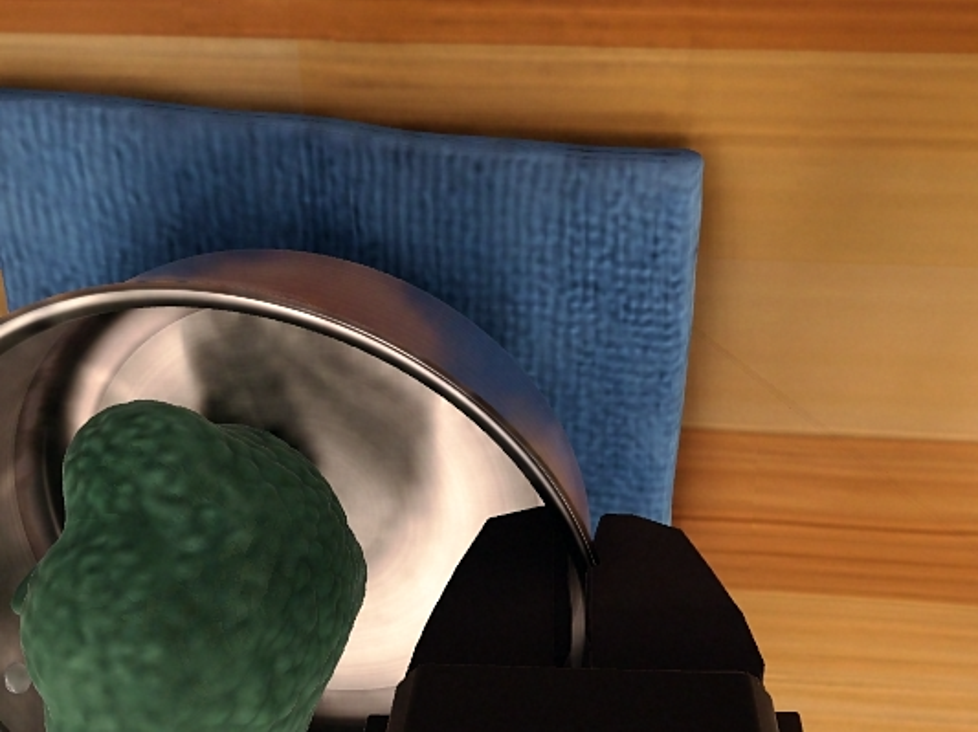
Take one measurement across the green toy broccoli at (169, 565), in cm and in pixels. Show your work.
Physical size ≈ 4.2 cm
Edges: (35, 565), (366, 565)
Size in pixels = 366 − 35 = 331 px
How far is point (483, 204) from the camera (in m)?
0.17
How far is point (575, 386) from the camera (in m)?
0.18
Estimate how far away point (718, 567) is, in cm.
20.0
